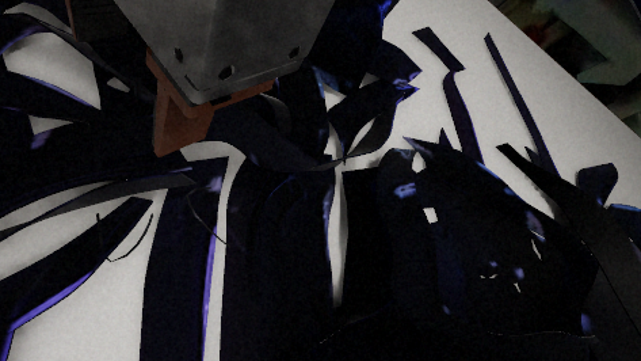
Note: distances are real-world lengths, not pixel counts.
So how far is the spot at column 460, row 173 from the spot at column 632, row 136?

roughly 755 mm

I need to know which is nearer the camera, the spot at column 203, row 37 or the spot at column 632, row 136.

the spot at column 203, row 37

Who's closer to the camera, the spot at column 514, row 133 or the spot at column 274, row 202?

the spot at column 274, row 202

